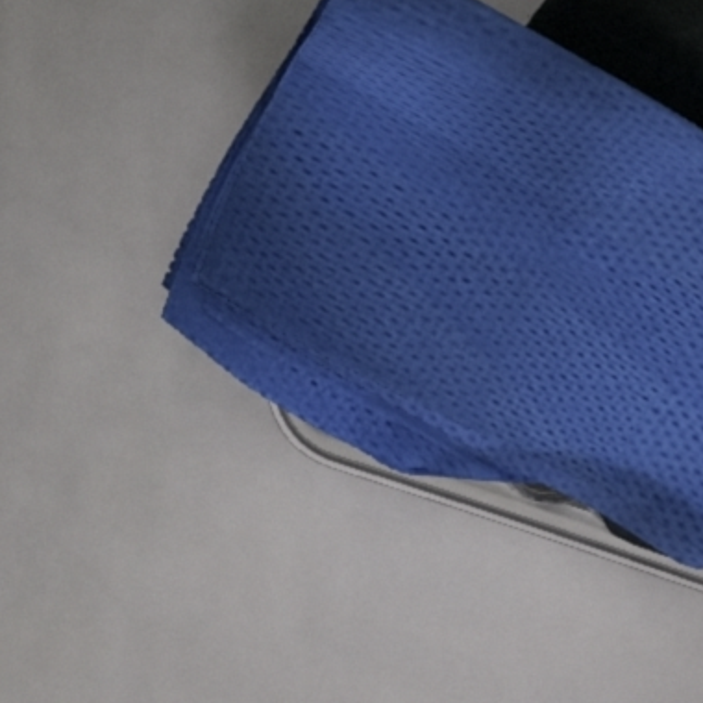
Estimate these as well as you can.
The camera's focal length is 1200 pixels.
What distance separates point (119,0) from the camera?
375 mm or so.
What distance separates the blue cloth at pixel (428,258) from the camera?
322 mm or so.
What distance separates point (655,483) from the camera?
344 mm or so.
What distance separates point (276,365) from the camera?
306 mm or so.
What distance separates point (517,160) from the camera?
302 mm or so.
